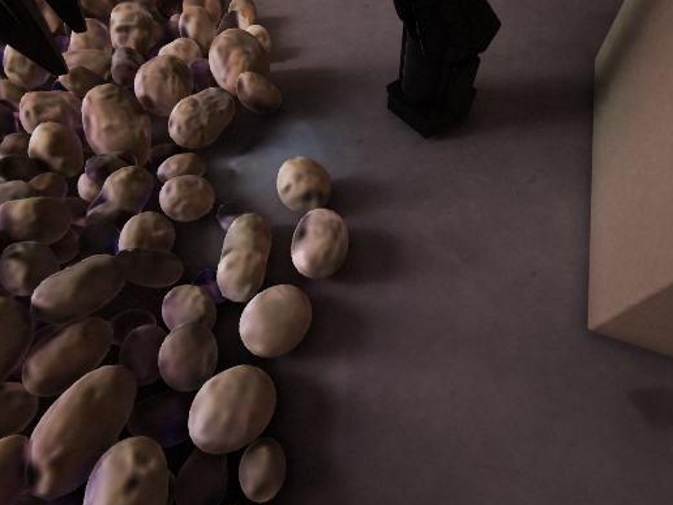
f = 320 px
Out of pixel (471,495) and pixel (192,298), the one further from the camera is pixel (192,298).
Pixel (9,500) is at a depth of 15.6cm.
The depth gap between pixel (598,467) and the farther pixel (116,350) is 5.6cm.
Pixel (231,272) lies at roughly 22.4cm from the camera.
